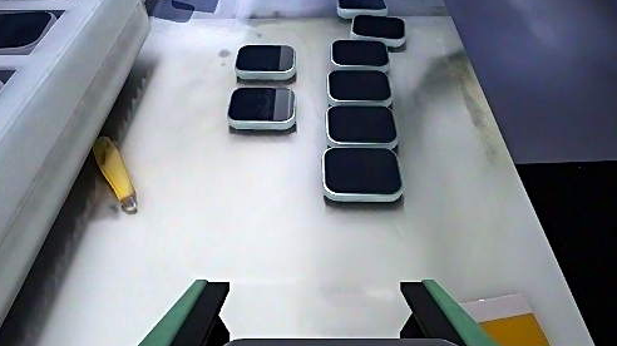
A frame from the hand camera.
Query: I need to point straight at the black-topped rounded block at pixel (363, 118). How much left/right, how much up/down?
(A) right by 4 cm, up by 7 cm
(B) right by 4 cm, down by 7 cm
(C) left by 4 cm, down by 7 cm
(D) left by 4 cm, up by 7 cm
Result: A
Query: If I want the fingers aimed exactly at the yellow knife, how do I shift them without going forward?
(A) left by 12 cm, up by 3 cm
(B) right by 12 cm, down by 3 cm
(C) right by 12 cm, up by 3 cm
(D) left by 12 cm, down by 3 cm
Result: A
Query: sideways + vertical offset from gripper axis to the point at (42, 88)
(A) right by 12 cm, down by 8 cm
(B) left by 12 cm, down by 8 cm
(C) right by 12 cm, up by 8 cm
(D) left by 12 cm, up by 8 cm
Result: D
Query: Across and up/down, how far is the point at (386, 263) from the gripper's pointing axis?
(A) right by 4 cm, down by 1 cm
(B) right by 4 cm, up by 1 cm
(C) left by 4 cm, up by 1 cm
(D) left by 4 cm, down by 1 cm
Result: A
